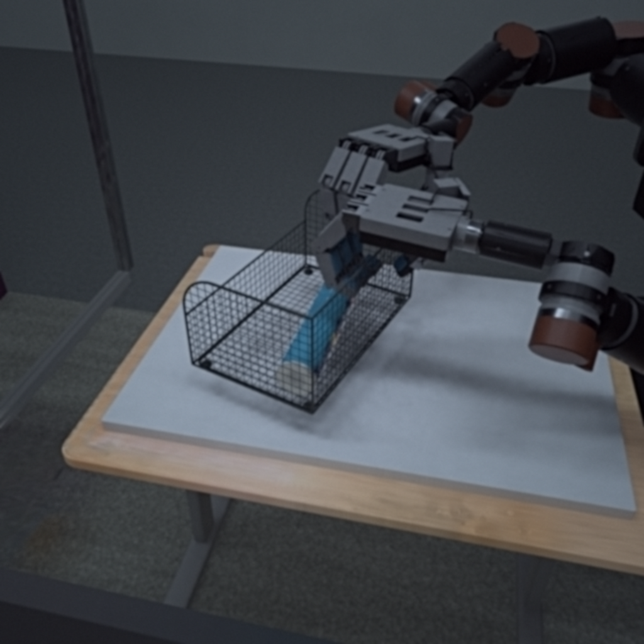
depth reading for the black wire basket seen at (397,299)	104.8 cm
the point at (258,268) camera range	126.4 cm
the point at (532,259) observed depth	79.0 cm
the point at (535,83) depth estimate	135.8 cm
